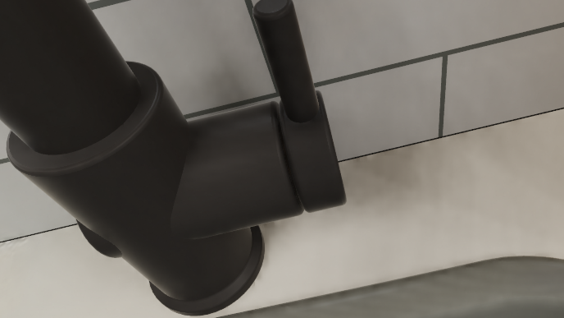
[request] Can you estimate how far point 115,126 is from the tap lever at 278,30, in inches?
[reply] Approximately 1.4 inches.
[request] Is the camera closer to the tap lever at 278,30 than to point 447,110? Reply YES or NO.
[reply] YES.
[request] Is point 132,16 or is point 115,126 the farther one from the camera?
[reply] Point 132,16.
[request] What's the as-the-crow-flies distance from point 132,16 to point 317,197, in inches?
[reply] Approximately 2.4 inches.
[request] Does point 152,114 lie farther from the camera than point 500,17? Reply YES or NO.
[reply] NO.
[request] How far away does point 317,197 sit from the point where this was shot, in inches?
[reply] Approximately 3.7 inches.
[request] For this image, determine the depth of point 90,42. Use inches.
[reply] Approximately 2.9 inches.
